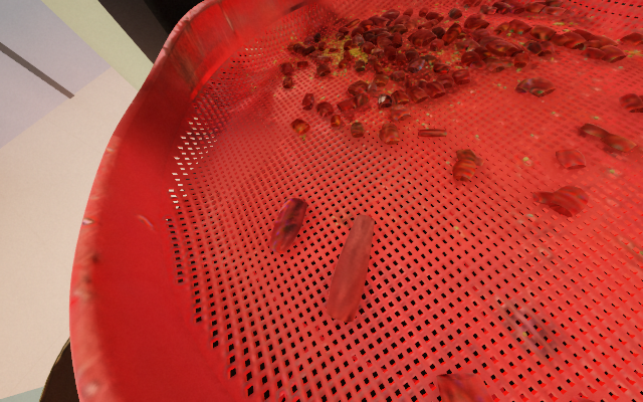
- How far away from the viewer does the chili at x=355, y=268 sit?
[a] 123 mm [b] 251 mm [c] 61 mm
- [a] 123 mm
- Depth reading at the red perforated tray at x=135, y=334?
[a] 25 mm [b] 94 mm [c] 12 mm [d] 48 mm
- [b] 94 mm
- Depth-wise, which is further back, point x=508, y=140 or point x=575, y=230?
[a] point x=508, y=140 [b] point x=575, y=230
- [a] point x=508, y=140
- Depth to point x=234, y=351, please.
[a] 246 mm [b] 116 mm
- [b] 116 mm
